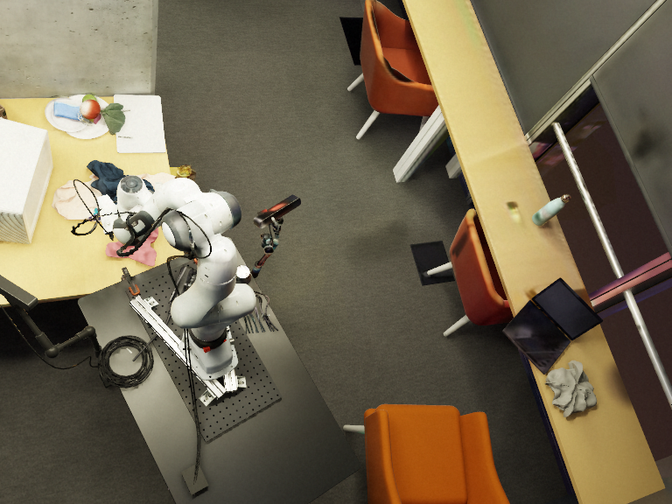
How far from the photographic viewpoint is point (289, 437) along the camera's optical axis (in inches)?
84.36

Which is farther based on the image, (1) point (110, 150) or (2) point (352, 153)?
(2) point (352, 153)

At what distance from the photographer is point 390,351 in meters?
3.393

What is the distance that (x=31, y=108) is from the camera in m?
2.571

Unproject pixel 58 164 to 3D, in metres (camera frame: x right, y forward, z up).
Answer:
(-1.139, 2.503, 0.357)

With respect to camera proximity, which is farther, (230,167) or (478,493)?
(230,167)

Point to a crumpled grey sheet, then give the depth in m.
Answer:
(577, 390), 2.703 m

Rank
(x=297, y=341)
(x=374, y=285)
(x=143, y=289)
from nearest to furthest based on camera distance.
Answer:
(x=143, y=289)
(x=297, y=341)
(x=374, y=285)

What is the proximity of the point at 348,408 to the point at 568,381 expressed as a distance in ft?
3.637

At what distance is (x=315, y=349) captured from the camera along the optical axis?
327.3 centimetres

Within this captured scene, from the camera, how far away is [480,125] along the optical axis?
325.6 cm

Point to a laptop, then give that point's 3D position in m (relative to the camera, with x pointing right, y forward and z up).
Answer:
[583, 318], at (1.117, 2.759, -0.302)

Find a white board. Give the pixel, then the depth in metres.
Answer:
(147, 139), 2.660 metres

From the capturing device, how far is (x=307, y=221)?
3.576 m

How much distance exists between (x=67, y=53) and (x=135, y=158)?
47.7 cm

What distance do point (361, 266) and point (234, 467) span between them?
5.609ft

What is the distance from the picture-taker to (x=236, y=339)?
2.226 m

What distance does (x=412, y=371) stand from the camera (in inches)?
133.14

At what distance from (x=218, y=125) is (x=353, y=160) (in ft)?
2.802

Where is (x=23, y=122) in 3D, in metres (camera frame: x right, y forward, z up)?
(-1.299, 2.535, 0.539)
